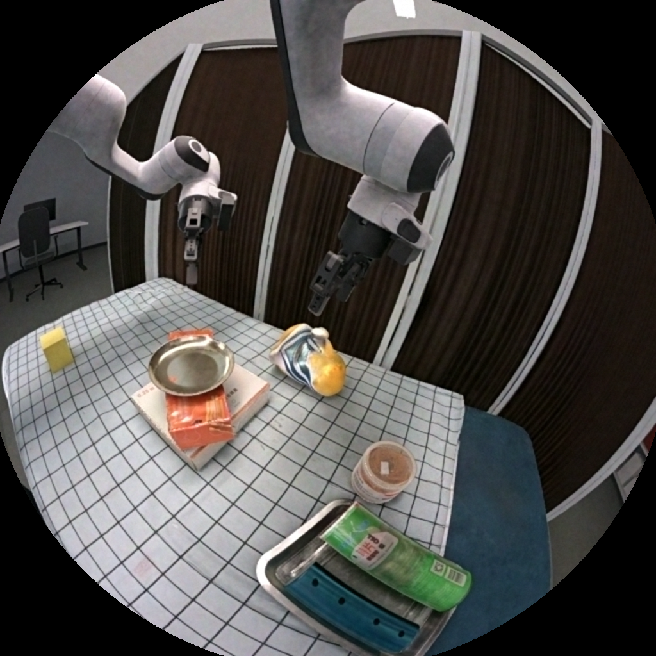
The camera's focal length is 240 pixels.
Q: checking depth order, the dark teal block @ 317,592 or the yellow block @ 65,355 nearer the camera?
A: Going with the dark teal block.
Q: The yellow plush toy @ 305,362 vs the round metal plate @ 212,363: is the first one nearer the camera?
A: No.
Q: depth check: pixel 134,330 vs the green can @ 414,563, which is farther
A: It would be pixel 134,330.
